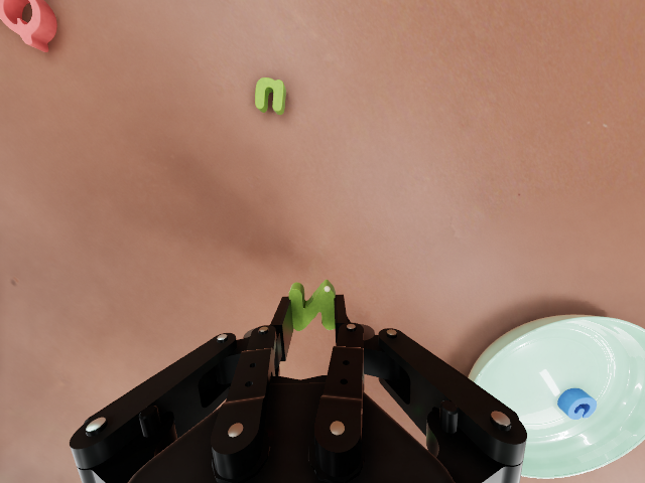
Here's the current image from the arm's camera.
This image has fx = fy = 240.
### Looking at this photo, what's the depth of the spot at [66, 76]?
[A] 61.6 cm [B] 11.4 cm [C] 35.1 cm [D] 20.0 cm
[D] 20.0 cm

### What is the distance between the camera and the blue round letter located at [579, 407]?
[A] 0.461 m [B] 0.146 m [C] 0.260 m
[C] 0.260 m

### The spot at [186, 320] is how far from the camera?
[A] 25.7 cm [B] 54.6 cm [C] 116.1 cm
[A] 25.7 cm

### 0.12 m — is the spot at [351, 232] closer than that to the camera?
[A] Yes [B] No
[B] No

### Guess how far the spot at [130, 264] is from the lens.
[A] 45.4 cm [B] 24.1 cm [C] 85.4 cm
[B] 24.1 cm

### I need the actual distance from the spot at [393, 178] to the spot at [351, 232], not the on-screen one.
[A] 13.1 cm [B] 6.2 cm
[B] 6.2 cm

